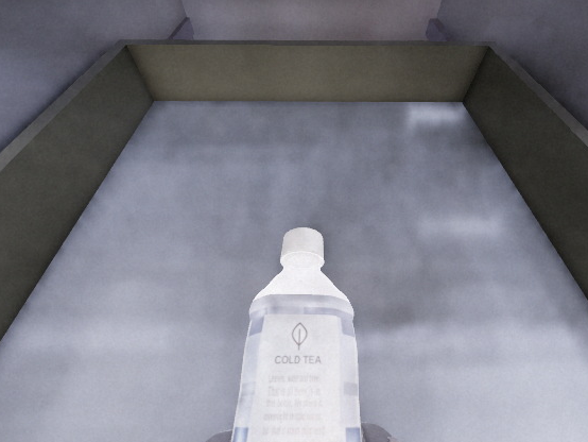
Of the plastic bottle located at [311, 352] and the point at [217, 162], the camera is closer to the plastic bottle located at [311, 352].
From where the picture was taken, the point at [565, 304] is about 208 millimeters away.
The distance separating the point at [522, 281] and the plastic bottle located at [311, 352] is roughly 223 millimeters.
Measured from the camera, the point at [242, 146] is 360 millimeters away.
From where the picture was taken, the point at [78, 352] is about 213 millimeters away.
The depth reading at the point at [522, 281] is 223 millimeters.
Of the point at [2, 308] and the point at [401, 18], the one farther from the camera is the point at [401, 18].
